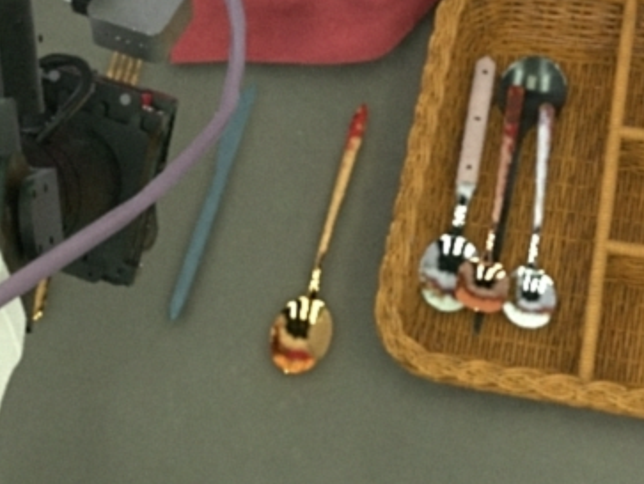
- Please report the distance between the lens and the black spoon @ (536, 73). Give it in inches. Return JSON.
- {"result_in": 40.3}
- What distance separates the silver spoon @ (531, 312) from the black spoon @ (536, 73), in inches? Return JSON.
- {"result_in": 6.9}
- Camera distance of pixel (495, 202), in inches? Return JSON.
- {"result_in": 38.0}
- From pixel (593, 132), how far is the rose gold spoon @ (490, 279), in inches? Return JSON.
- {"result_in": 5.3}
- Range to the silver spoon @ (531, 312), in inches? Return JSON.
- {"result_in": 37.4}
